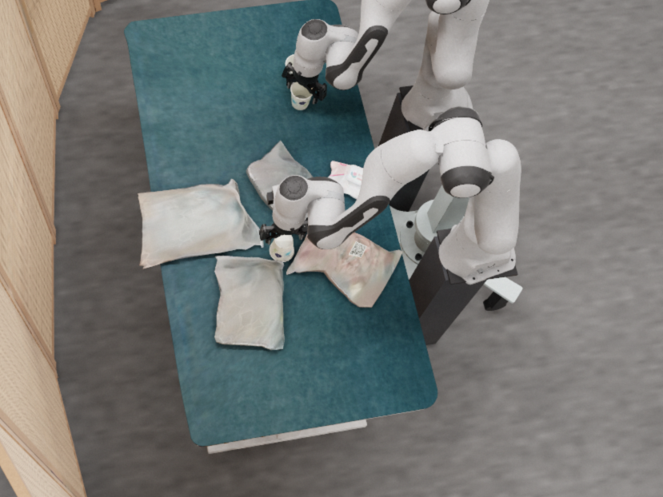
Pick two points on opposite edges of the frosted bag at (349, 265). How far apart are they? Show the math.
Real size: about 26.9 cm
Endpoints: (301, 243), (386, 282)
Size in pixels = sqrt((386 - 301)^2 + (282 - 243)^2) = 94 px
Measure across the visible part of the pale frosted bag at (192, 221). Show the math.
Real size: about 30.7 cm
Endpoints: (142, 230), (246, 212)
Size in pixels = sqrt((246 - 142)^2 + (230 - 212)^2) = 106 px
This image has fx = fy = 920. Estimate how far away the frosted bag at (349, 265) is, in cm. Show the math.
Depth = focal length * real size / size in pixels = 920 * 26.9 / 94 = 263.3 cm
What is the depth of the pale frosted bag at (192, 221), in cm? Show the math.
Depth = focal length * real size / size in pixels = 920 * 30.7 / 106 = 266.5 cm
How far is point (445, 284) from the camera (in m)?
2.727
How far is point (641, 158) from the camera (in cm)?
369.4
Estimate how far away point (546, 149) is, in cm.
369.5
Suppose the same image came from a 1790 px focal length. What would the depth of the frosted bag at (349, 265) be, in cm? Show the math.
Depth = focal length * real size / size in pixels = 1790 * 26.9 / 94 = 512.2 cm
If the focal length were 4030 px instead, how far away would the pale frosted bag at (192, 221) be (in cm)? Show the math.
Depth = focal length * real size / size in pixels = 4030 * 30.7 / 106 = 1167.2 cm
